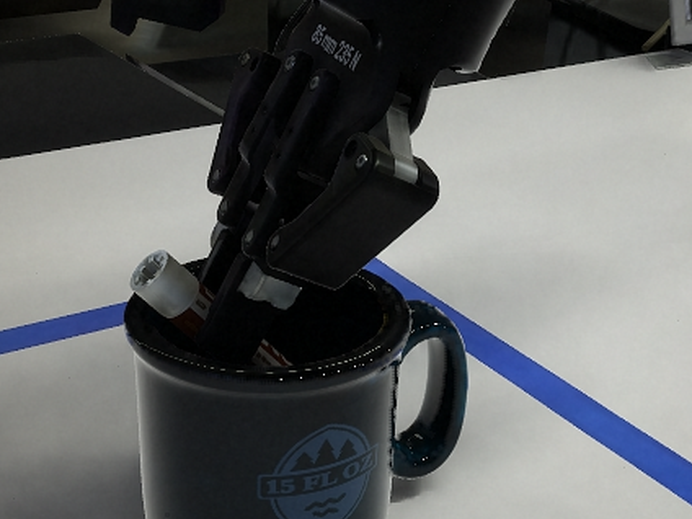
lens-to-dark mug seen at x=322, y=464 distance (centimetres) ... 44.8
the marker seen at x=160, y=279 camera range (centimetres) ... 44.4
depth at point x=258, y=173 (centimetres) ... 46.0
